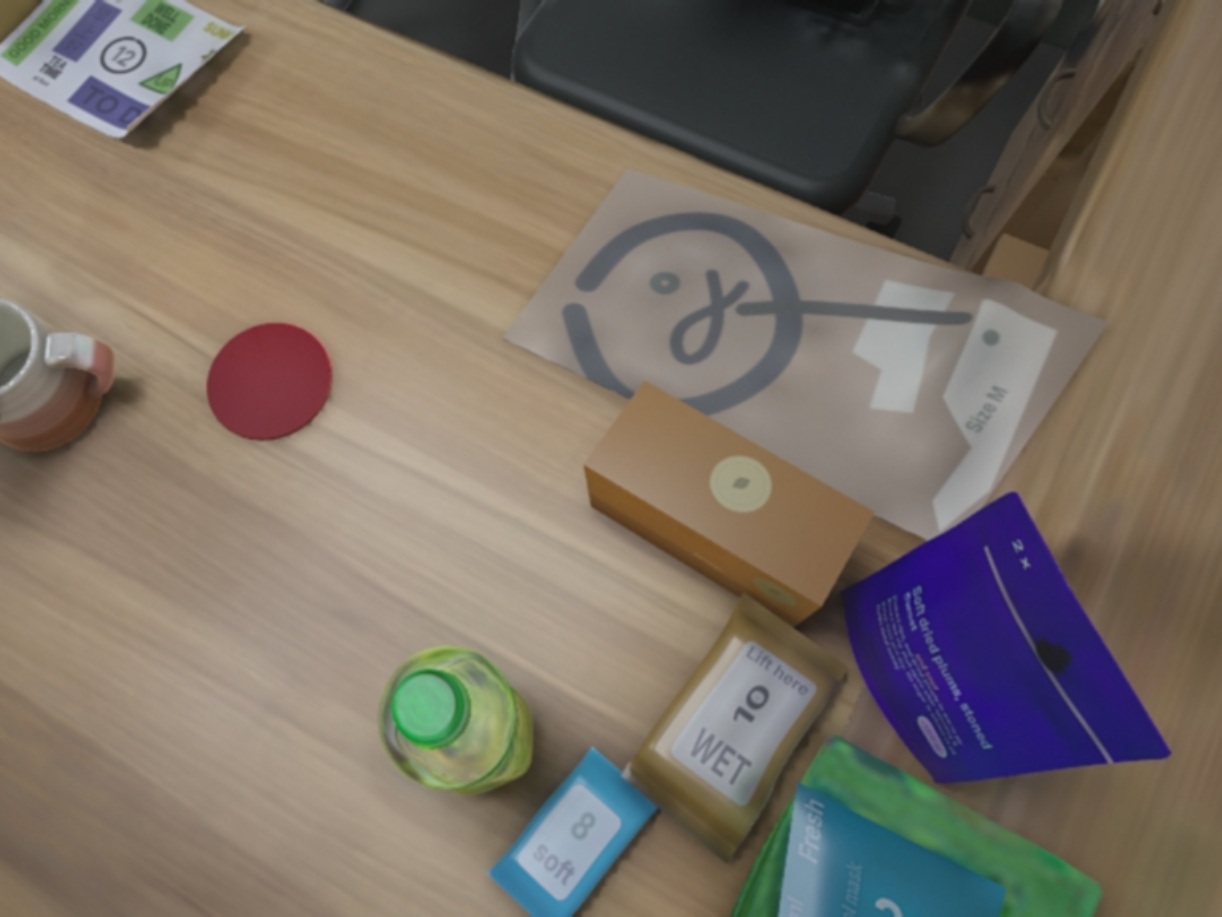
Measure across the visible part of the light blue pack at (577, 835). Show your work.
True size ≈ 9.0 cm
Endpoints: (520, 905), (624, 778)
Apparent size = √((624 - 520)² + (905 - 778)²) = 164 px
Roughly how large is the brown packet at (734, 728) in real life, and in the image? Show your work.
True size ≈ 13.0 cm
Endpoints: (673, 819), (800, 632)
Apparent size = √((800 - 673)² + (819 - 632)²) = 226 px
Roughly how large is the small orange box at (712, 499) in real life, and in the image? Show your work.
True size ≈ 14.7 cm
Endpoints: (603, 437), (840, 573)
Apparent size = √((840 - 603)² + (573 - 437)²) = 273 px
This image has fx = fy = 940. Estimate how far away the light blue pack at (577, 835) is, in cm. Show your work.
Depth = focal length × true size / apparent size = 940 × 9.0 / 164 = 51.6 cm
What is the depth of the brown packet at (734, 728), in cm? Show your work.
Depth = focal length × true size / apparent size = 940 × 13.0 / 226 = 54.1 cm
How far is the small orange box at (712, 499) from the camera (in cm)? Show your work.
Depth = focal length × true size / apparent size = 940 × 14.7 / 273 = 50.6 cm
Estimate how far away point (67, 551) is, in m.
0.624
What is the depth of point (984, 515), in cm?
42.4
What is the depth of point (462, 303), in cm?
66.1
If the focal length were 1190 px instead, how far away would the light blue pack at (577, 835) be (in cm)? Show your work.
Depth = focal length × true size / apparent size = 1190 × 9.0 / 164 = 65.3 cm
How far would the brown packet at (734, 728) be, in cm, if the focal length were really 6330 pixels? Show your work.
Depth = focal length × true size / apparent size = 6330 × 13.0 / 226 = 364.1 cm
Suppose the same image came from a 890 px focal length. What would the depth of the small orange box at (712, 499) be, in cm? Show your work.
Depth = focal length × true size / apparent size = 890 × 14.7 / 273 = 47.9 cm
